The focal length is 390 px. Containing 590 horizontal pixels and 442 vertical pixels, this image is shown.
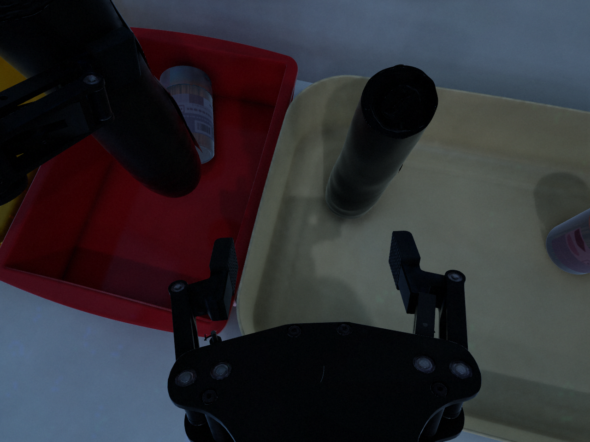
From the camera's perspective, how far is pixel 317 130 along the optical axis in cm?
38.2

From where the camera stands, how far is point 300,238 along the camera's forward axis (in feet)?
1.167

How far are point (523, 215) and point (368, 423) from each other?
323mm

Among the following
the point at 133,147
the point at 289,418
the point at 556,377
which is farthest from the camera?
the point at 556,377

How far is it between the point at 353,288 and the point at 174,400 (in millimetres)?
247

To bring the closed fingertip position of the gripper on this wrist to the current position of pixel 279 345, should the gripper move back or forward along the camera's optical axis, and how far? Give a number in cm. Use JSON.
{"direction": "back", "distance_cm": 5.2}

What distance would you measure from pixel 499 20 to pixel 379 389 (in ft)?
0.989

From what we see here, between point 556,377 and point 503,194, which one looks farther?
point 503,194

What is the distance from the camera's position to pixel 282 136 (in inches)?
12.17

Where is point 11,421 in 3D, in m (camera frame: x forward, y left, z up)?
(0.325, 0.237, -0.168)

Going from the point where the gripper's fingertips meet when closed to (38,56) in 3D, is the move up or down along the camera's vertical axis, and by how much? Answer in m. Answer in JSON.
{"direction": "up", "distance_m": 0.072}

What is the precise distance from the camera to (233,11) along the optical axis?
1.171 ft

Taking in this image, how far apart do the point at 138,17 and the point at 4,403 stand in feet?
1.248

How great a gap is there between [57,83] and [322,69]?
12.18 inches

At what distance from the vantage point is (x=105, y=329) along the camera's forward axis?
0.345 m

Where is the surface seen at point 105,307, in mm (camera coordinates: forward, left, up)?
(277, 135, -62)

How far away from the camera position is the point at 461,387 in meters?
0.108

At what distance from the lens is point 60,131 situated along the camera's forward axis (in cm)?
13.2

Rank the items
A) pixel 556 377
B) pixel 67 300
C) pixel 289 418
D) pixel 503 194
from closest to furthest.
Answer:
pixel 289 418, pixel 67 300, pixel 556 377, pixel 503 194

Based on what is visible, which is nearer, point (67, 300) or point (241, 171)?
point (67, 300)

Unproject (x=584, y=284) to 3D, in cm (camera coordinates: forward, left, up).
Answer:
(33.5, -24.9, -5.5)

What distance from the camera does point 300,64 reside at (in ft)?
1.314

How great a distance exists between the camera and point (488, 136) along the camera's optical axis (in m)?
0.352

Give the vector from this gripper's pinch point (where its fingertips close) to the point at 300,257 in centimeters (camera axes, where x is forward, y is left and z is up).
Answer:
(17.6, 0.3, -1.9)

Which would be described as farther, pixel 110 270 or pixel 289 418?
pixel 110 270

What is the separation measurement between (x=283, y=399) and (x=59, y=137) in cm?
11.3

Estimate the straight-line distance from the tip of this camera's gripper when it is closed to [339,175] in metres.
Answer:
0.136
